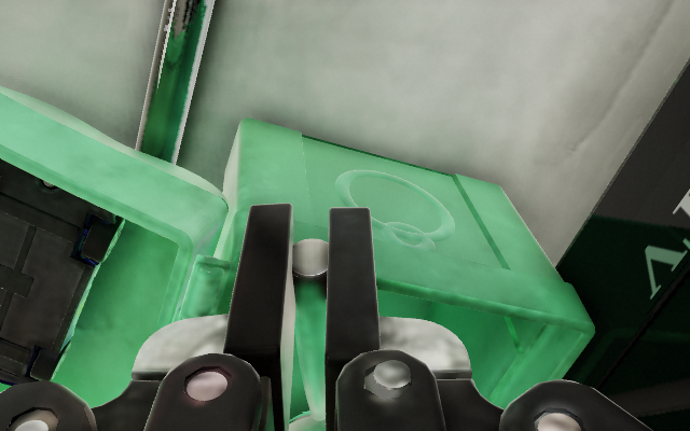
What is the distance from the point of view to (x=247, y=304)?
0.10m

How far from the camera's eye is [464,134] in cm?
18.7

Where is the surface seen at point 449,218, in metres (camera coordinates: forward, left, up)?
(0.167, -0.025, -0.001)

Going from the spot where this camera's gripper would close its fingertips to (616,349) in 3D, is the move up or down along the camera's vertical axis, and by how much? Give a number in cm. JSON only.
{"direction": "down", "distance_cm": 2.1}

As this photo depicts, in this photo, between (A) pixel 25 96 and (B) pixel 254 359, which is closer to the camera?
(B) pixel 254 359

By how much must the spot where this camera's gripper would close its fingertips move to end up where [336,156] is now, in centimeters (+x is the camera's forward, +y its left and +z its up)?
(5.4, -0.4, 2.1)

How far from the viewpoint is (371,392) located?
7.8 centimetres

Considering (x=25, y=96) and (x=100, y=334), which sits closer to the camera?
(x=25, y=96)

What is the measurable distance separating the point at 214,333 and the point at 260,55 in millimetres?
92

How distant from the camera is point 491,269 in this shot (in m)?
0.15

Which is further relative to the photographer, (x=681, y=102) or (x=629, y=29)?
(x=629, y=29)

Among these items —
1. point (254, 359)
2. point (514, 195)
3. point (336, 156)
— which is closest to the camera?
point (254, 359)

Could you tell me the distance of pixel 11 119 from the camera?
13.4 cm

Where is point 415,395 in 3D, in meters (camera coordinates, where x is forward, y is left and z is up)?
(0.078, -0.008, -0.020)

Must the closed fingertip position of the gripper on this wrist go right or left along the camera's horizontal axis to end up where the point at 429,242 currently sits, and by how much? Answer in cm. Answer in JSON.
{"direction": "right", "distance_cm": 2.4}

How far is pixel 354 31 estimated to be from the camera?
6.58 inches

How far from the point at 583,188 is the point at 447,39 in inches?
2.51

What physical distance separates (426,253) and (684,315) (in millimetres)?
49

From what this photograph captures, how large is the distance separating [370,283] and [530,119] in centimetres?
10.5

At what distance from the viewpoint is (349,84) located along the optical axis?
0.17 meters

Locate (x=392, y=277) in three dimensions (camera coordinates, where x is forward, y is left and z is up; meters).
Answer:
(0.133, -0.009, -0.012)

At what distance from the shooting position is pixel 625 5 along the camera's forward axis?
0.560ft

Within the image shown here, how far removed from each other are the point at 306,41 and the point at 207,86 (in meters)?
0.03

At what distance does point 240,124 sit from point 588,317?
93 millimetres

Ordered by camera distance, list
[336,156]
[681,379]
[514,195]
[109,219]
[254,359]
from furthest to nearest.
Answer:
[514,195], [336,156], [109,219], [681,379], [254,359]

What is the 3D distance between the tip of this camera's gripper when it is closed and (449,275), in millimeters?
32

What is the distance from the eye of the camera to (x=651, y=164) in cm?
14.1
